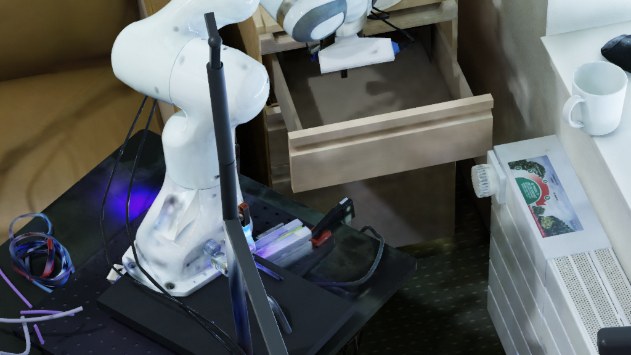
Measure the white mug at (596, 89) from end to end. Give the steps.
Physical span: about 12.6 cm
Edge pixels: (586, 133), (604, 61)
Span in the image = sqrt((604 - 586)^2 + (133 - 61)^2) = 74 px
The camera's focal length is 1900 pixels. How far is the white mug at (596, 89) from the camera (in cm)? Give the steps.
Depth = focal length * physical span / span in the image = 1900 * 12.6 / 74 = 323.5 cm
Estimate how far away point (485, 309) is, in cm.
397.5
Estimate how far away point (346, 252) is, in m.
3.097
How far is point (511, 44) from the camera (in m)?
3.672
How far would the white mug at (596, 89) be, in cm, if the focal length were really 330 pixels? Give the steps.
Depth = focal length * physical span / span in the image = 330 * 12.6 / 74 = 56.2 cm
